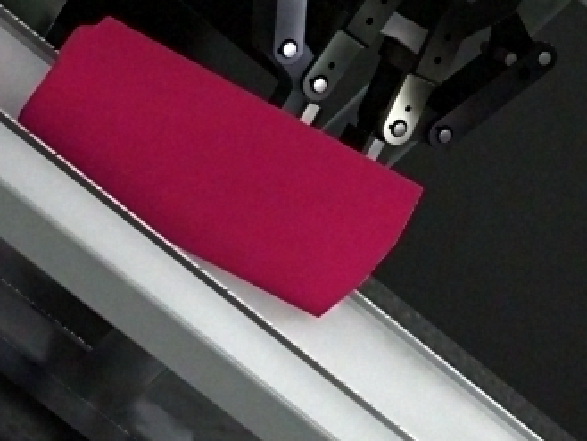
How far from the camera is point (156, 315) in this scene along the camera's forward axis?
84.3 centimetres

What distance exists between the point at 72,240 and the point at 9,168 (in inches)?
1.28

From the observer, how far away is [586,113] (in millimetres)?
2567

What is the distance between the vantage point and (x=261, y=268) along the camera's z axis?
0.91 meters

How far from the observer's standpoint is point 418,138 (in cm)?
94.1

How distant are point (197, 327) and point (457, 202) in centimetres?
148.0

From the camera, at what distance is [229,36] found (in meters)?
1.96

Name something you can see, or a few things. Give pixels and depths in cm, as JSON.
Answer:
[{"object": "magenta holder", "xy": [307, 249], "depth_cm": 91.2}]

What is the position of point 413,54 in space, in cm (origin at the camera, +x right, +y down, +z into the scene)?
(4.5, -6.3, 92.9)

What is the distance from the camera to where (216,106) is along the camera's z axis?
2.855 feet

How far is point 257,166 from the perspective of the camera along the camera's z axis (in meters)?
0.89

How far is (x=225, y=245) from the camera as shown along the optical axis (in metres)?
0.90

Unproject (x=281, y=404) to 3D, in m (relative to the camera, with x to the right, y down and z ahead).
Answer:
(-0.004, 0.064, 0.855)
